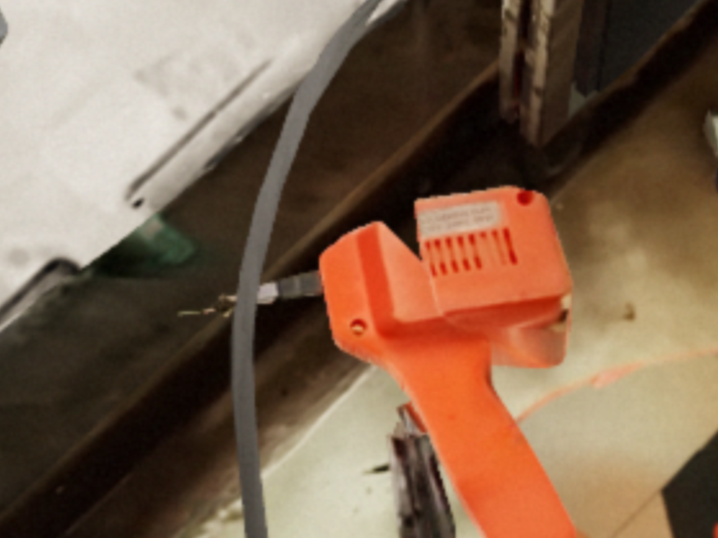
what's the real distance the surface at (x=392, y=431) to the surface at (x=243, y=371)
I'd say 45.5 centimetres.
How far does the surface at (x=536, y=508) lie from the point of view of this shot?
69.8 centimetres, roughly.
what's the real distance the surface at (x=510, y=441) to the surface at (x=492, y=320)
Looks like 5.4 centimetres.
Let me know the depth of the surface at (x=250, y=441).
Its depth is about 31.1 centimetres.
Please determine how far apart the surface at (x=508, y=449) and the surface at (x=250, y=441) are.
Roughly 40.7 centimetres.
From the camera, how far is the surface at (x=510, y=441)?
Around 70.7 centimetres.
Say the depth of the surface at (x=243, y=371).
The surface at (x=243, y=371) sits about 31.4 centimetres away.
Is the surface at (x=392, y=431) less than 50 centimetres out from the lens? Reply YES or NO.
NO
